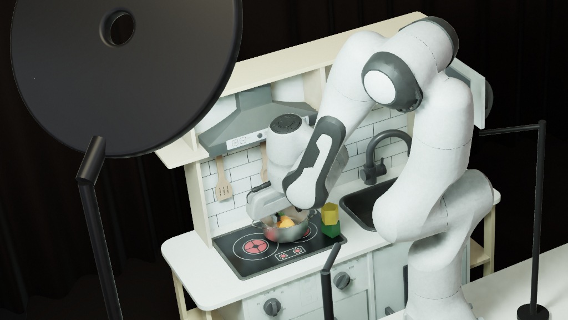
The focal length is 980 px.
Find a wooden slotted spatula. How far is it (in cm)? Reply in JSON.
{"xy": [221, 169], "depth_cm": 229.1}
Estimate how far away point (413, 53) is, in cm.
173.5
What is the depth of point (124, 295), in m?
3.087
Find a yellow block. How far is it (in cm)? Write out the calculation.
Pixel: (331, 216)
Edges: (329, 202), (330, 224)
Apparent span = √((330 − 329)² + (224 − 202)²) = 22 px
Physical span ≈ 5.3 cm
Depth = focal length × physical span / apparent span = 980 × 5.3 / 22 = 236.1 cm
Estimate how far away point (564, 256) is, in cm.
235.1
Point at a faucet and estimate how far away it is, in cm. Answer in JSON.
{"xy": [370, 144], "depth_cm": 243.7}
